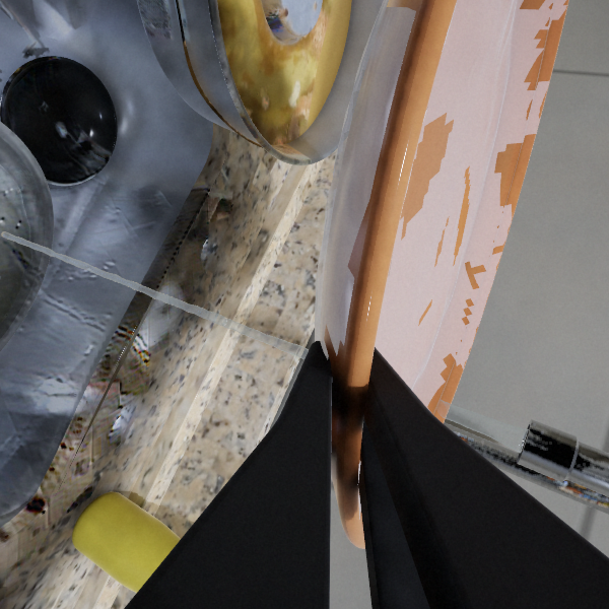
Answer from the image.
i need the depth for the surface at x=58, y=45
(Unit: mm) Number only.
447
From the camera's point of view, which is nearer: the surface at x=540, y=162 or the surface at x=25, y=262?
surface at x=25, y=262
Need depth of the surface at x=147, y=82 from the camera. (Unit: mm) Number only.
500
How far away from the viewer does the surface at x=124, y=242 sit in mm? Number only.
496
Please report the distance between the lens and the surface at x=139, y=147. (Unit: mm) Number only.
535
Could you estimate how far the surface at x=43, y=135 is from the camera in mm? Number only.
459
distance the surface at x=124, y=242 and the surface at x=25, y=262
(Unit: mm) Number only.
95
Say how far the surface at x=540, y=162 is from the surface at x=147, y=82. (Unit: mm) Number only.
461
